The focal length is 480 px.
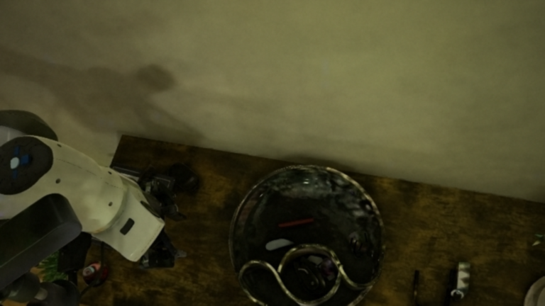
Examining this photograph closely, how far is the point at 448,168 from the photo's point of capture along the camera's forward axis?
2.821 ft

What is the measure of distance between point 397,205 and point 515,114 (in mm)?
306

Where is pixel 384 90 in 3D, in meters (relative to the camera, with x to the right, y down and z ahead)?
(0.158, -0.089, 0.685)

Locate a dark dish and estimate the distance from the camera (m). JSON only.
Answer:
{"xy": [292, 200], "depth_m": 0.923}

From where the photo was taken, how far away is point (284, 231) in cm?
90.3

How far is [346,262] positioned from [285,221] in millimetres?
135

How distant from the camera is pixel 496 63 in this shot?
1.917ft

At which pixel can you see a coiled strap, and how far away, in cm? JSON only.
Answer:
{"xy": [304, 277], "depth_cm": 85.0}

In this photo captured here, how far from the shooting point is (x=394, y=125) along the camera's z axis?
766 mm

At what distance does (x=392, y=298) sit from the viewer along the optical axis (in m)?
0.84

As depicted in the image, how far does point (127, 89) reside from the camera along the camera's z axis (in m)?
0.85

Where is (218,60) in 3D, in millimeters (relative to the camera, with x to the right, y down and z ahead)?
(-78, -136, 708)

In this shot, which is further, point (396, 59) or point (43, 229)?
point (396, 59)

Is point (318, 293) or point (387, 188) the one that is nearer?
point (318, 293)

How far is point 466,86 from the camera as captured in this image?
63.6 centimetres

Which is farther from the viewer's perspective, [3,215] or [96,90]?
[96,90]

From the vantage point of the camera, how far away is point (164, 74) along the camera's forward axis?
77.5 centimetres

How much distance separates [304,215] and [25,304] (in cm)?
124.1

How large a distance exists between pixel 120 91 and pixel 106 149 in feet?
1.08
